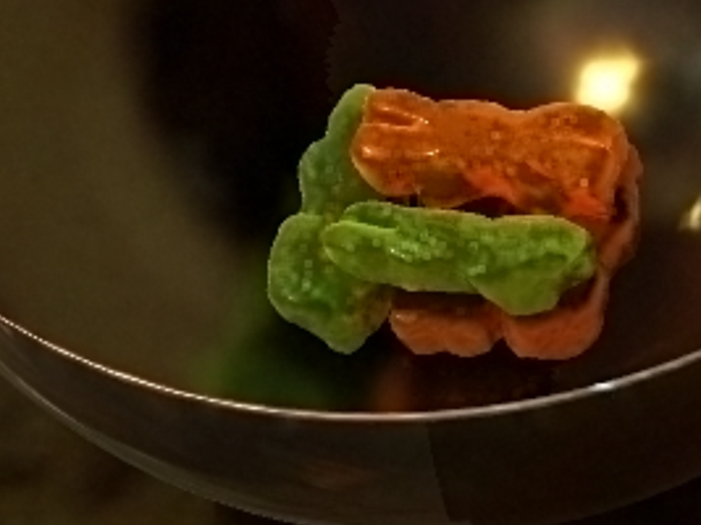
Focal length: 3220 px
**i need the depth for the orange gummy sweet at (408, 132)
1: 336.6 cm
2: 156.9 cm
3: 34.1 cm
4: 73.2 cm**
3: 34.1 cm

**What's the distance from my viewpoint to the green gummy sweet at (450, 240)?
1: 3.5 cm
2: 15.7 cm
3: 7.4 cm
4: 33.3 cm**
4: 33.3 cm

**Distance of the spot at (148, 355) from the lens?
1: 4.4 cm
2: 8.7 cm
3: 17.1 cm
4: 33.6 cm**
4: 33.6 cm

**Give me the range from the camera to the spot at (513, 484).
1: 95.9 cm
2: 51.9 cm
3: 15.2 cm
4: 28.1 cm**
4: 28.1 cm

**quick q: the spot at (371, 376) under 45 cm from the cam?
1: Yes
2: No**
1: Yes

